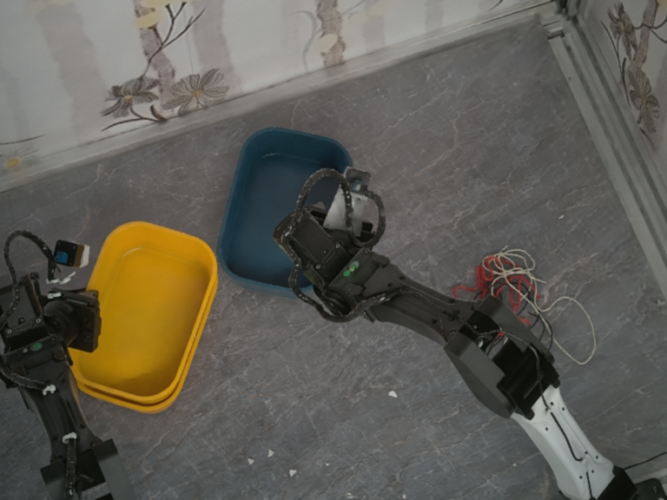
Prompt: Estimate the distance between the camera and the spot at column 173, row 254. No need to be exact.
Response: I'd say 8 feet.

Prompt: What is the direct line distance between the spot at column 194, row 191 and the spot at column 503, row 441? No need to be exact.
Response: About 2 feet apart.

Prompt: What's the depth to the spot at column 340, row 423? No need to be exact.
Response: Estimated at 8 feet.

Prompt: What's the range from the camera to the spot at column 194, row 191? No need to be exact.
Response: About 9 feet.

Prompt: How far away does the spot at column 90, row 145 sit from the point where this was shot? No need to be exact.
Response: About 9 feet from the camera.

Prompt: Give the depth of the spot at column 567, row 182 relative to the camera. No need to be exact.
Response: Approximately 9 feet.

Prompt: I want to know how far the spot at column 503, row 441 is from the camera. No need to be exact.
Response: The depth is 8 feet.

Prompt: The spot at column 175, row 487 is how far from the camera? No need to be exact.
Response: I'd say 8 feet.

